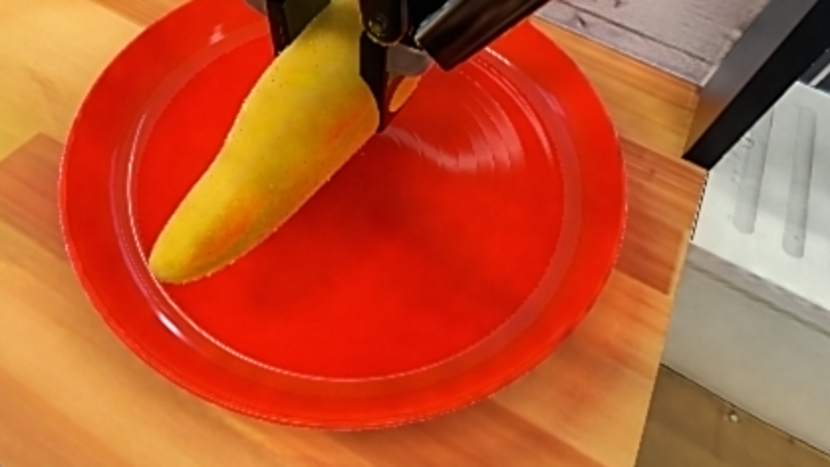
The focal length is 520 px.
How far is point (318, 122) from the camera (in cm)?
13.7
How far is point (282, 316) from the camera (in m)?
0.155
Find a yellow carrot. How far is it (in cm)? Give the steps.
Pixel: (269, 154)
Opposite edges: (240, 113), (329, 176)
Apparent size = √((329 − 240)² + (176 − 113)²) = 109 px
Actual size ≈ 2.9 cm
Depth = focal length × actual size / apparent size = 520 × 2.9 / 109 = 13.8 cm
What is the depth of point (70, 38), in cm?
21.4
